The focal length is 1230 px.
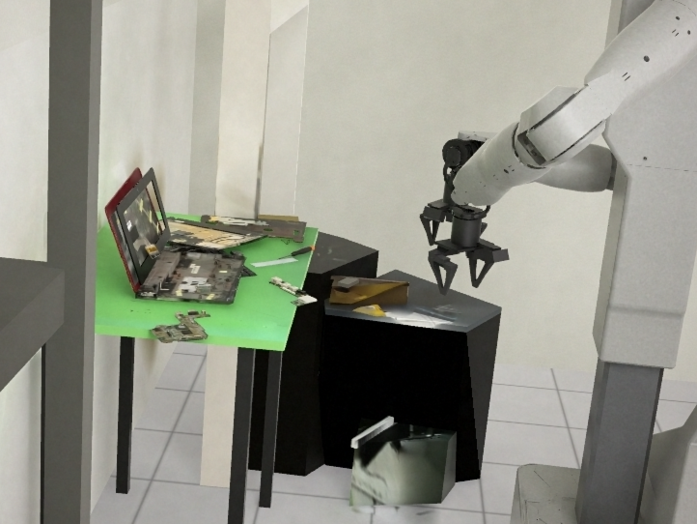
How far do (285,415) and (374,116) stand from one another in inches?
45.82

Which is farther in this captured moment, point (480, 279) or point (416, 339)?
point (416, 339)

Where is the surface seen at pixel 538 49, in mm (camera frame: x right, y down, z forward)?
(605, -676, 3911)

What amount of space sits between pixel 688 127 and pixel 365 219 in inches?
73.12

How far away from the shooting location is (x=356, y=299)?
3117 mm

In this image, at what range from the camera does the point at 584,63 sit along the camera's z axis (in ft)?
12.849

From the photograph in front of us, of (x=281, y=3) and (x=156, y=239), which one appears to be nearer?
(x=156, y=239)

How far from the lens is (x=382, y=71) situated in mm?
3956

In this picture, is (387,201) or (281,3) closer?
(281,3)

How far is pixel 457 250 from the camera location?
237.2 cm

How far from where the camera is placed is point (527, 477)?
2.893 meters

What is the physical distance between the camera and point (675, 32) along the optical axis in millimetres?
2004

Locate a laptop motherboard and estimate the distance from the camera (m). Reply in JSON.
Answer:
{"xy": [186, 332], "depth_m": 2.252}

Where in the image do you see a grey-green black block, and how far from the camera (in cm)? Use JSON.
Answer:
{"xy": [376, 473], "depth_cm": 318.5}

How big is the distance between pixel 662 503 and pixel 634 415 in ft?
0.638

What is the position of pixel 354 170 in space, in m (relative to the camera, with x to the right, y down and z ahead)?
(0.021, -0.302, 4.059)

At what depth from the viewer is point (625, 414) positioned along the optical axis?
2.572 metres

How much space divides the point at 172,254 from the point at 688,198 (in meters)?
1.067

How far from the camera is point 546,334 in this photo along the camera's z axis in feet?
13.771
